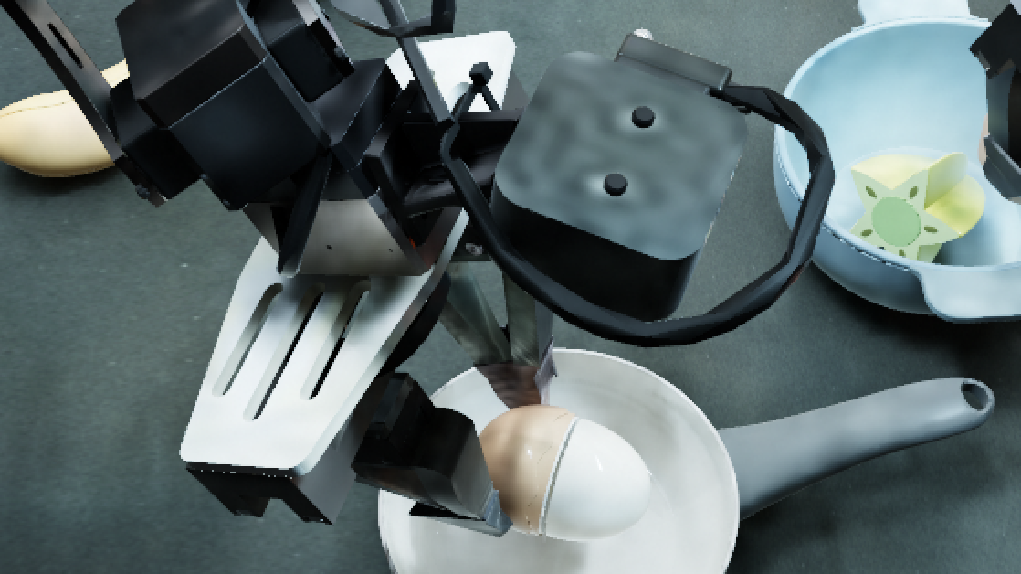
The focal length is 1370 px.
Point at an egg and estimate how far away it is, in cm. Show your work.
Position in the image: (581, 509)
Endpoints: (588, 541), (618, 435)
Size in the image = sqrt((618 - 588)^2 + (541 - 435)^2) = 110 px
Physical size: about 3.5 cm
Depth = focal length * physical size / size in the image = 1370 * 3.5 / 110 = 43.6 cm
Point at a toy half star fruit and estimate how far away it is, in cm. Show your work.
Position in the image: (910, 187)
Endpoints: (863, 207), (984, 207)
Size in the image = 984 - 863 = 121 px
Physical size: about 4.2 cm
Depth = focal length * physical size / size in the image = 1370 * 4.2 / 121 = 47.6 cm
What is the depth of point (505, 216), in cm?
29.3
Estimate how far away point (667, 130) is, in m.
0.299
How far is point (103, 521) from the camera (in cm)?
49.1
